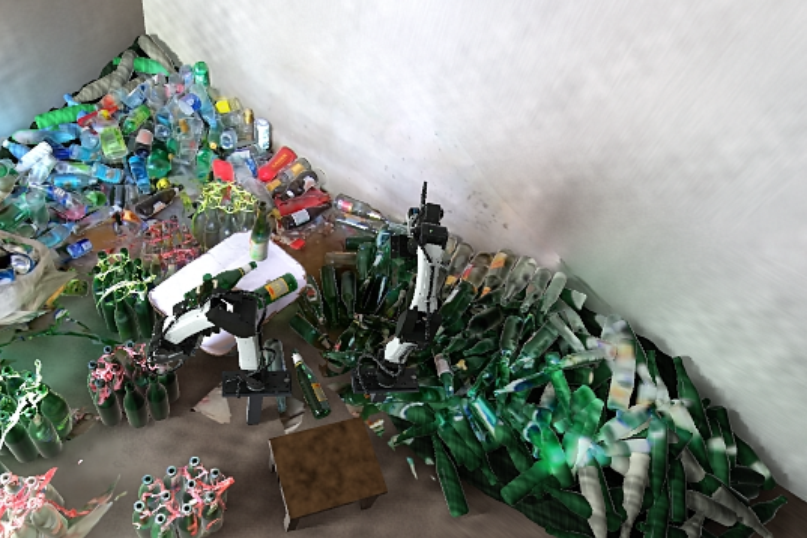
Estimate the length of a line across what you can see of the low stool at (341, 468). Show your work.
Physical size: about 30.1 cm
Opposite edges: (279, 484), (377, 460)
Size in the image = sqrt((377 - 279)^2 + (484 - 460)^2) = 101 px
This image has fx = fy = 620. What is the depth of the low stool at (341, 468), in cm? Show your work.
Depth = focal length * physical size / size in the image = 620 * 30.1 / 101 = 184.8 cm
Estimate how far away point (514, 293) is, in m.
2.15
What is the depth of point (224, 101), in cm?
269.0
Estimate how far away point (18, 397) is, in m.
1.74
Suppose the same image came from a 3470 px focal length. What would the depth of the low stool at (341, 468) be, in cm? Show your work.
Depth = focal length * physical size / size in the image = 3470 * 30.1 / 101 = 1034.1 cm
